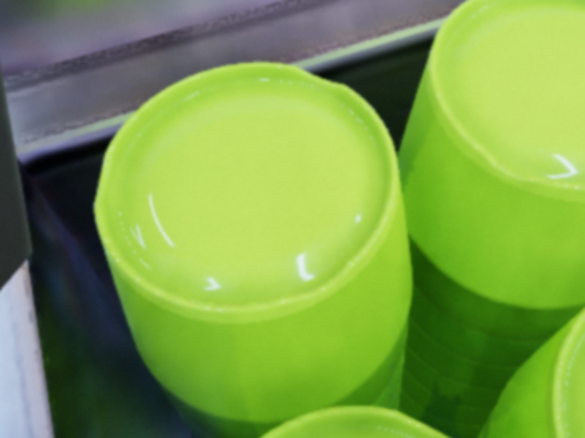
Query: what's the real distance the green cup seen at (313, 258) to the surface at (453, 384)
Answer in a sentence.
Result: I'd say 19.2 centimetres.
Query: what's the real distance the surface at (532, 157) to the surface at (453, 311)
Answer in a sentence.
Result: I'd say 9.8 centimetres.
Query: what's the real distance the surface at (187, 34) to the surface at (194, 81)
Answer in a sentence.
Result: I'd say 5.5 centimetres.
